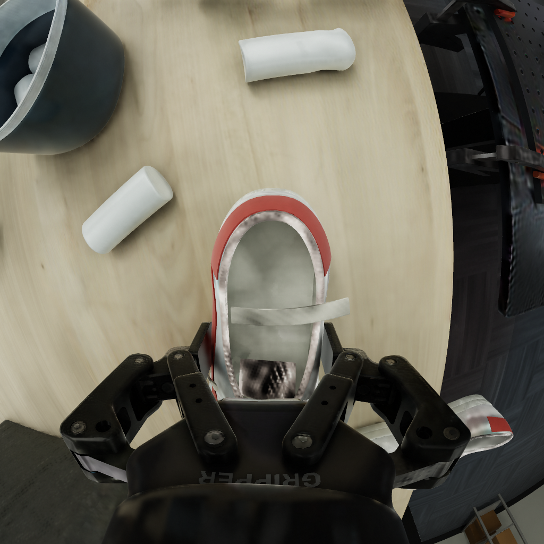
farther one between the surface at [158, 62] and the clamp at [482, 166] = clamp at [482, 166]
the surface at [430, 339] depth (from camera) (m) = 0.252
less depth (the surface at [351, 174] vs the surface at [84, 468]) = surface at [84, 468]
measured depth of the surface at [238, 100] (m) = 0.195
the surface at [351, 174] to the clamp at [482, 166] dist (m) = 0.208
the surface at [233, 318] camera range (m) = 0.129
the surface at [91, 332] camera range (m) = 0.255
